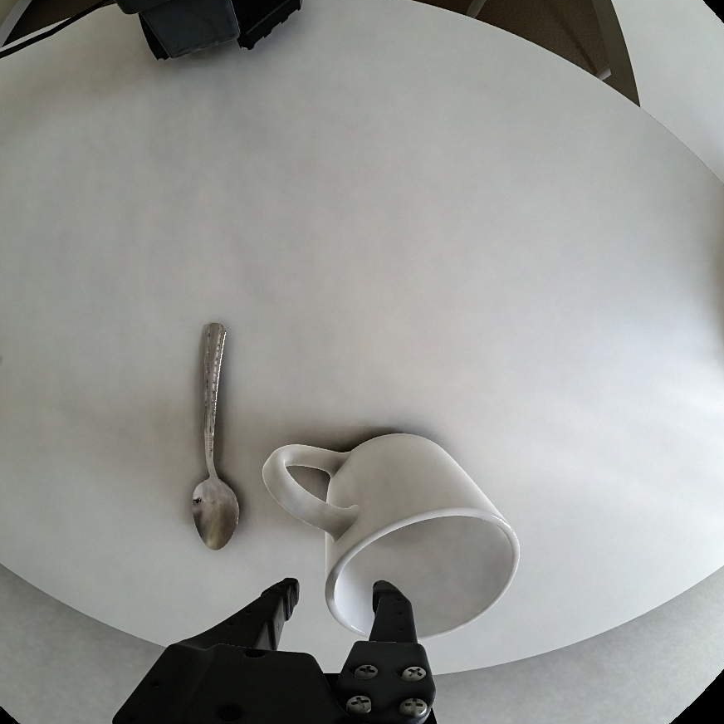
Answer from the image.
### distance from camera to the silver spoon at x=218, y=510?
0.195 meters.

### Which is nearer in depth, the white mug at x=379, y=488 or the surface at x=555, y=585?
The white mug at x=379, y=488.

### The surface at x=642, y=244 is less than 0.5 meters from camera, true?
Yes.

